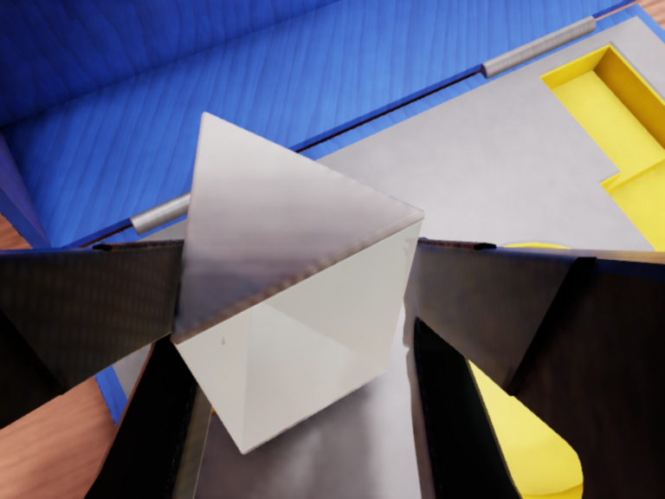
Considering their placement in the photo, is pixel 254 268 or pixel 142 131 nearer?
pixel 254 268

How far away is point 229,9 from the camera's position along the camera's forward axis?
0.480 feet

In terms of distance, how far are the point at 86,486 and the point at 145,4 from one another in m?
0.111

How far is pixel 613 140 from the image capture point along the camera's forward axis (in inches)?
6.67

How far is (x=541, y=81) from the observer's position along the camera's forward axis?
6.38 inches

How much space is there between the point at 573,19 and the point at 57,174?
144 millimetres

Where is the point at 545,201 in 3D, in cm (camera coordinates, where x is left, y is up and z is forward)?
(-5.3, 1.2, 14.6)

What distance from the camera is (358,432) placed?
0.393 feet

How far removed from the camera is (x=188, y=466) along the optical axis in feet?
0.229

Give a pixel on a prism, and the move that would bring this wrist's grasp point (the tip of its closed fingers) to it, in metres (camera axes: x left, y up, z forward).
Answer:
(279,226), offset (0.003, 0.006, -0.025)

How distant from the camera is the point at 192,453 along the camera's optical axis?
72mm

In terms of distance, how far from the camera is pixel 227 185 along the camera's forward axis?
0.068 meters

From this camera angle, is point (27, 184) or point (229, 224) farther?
point (27, 184)

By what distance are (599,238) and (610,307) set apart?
0.421 feet

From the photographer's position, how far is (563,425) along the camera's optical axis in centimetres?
3.1

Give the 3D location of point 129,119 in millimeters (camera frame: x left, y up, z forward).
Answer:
(49, 31, 143)

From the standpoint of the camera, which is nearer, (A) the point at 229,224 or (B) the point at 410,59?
(A) the point at 229,224

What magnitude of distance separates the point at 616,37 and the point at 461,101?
0.055 meters
